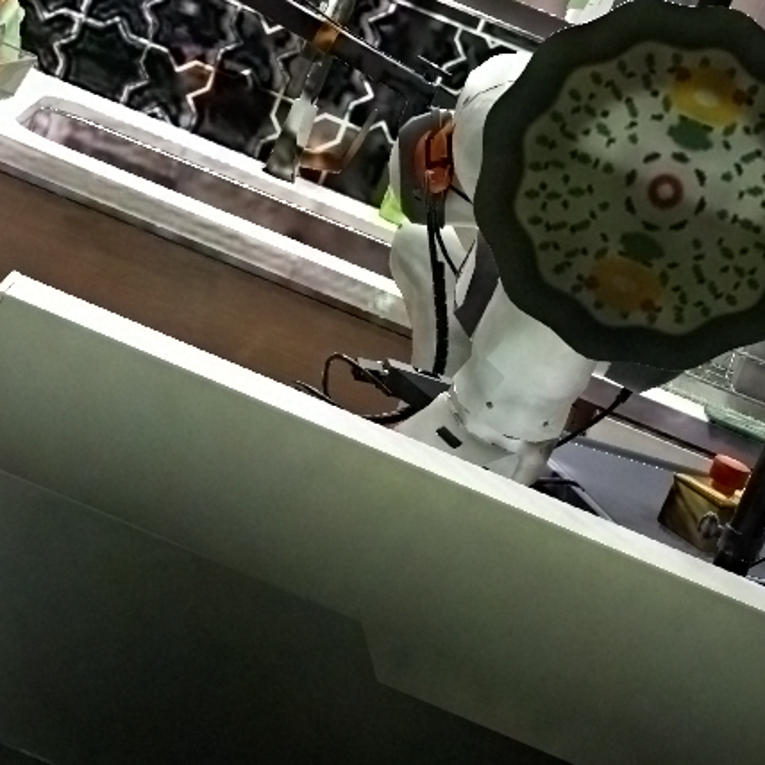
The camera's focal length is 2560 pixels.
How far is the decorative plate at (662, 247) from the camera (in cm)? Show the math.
Physical size ~ 21.7 cm
Edge pixels: (597, 18), (728, 351)
Size in the image = sqrt((728 - 597)**2 + (351 - 18)**2) = 358 px
Distance = focal length * physical size / size in the image = 2560 * 21.7 / 358 = 155.2 cm
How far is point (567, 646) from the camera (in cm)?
161.5
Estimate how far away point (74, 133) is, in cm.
381.9
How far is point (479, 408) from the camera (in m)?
1.838
